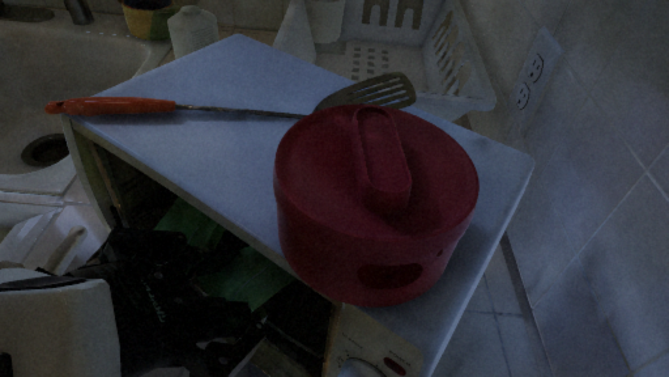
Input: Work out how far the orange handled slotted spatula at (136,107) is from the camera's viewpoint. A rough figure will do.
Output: 34 centimeters
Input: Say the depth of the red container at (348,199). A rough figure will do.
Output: 22 centimeters
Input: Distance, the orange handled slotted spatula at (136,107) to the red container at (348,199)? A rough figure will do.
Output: 22 centimeters
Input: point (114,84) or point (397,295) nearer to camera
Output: point (397,295)
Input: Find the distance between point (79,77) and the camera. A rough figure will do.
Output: 92 centimeters
